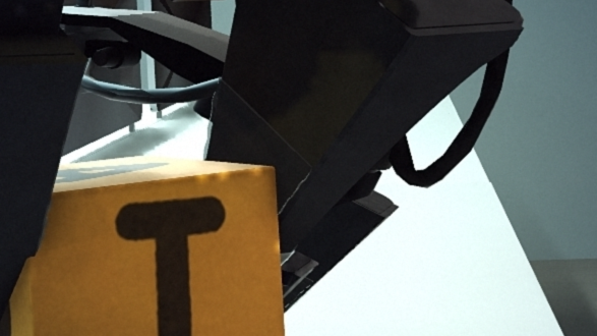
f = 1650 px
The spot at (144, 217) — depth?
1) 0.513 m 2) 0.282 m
2
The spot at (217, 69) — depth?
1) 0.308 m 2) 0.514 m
2
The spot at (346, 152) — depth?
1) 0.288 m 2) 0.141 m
1
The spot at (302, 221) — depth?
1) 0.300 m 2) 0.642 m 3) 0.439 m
1
